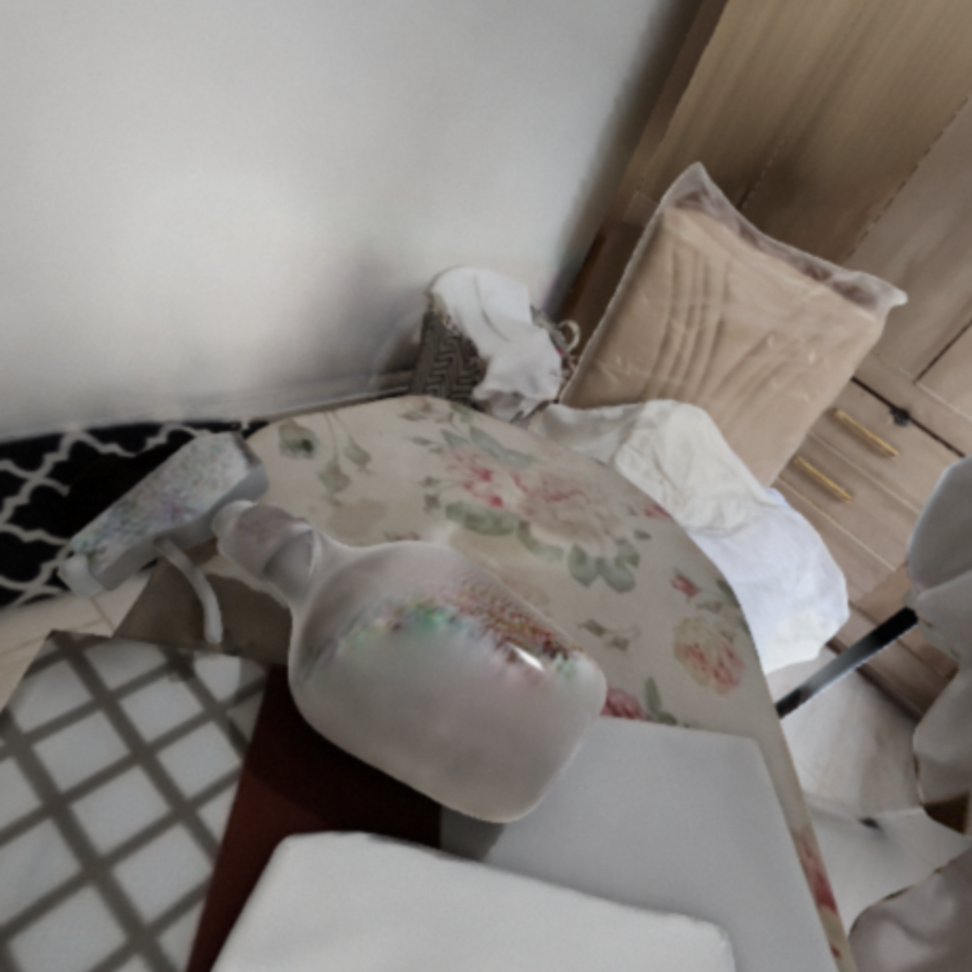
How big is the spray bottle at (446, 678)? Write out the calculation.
Actual span ≈ 14.4 cm
Endpoints: (263, 568), (574, 755)
Span in the image = √((574 − 263)² + (755 − 568)²) = 363 px
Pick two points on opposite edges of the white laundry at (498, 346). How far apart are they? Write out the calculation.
Actual span ≈ 47.9 cm
Endpoints: (448, 267), (536, 405)
Span in the image = √((536 − 448)² + (405 − 267)²) = 164 px
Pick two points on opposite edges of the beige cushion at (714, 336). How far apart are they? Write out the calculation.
Actual span ≈ 44.1 cm
Endpoints: (622, 278), (826, 408)
Span in the image = √((826 − 622)² + (408 − 278)²) = 242 px
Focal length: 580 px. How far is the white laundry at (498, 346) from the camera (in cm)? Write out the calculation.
Distance from the camera = focal length × actual span / span in the image = 580 × 47.9 / 164 = 169.4 cm
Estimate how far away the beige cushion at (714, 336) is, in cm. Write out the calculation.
Distance from the camera = focal length × actual span / span in the image = 580 × 44.1 / 242 = 105.7 cm
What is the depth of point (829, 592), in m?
0.96
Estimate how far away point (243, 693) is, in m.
0.24
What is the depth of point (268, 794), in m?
0.22
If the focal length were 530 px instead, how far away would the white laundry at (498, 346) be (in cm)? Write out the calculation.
Distance from the camera = focal length × actual span / span in the image = 530 × 47.9 / 164 = 154.8 cm
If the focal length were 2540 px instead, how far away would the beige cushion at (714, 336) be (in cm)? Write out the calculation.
Distance from the camera = focal length × actual span / span in the image = 2540 × 44.1 / 242 = 462.9 cm
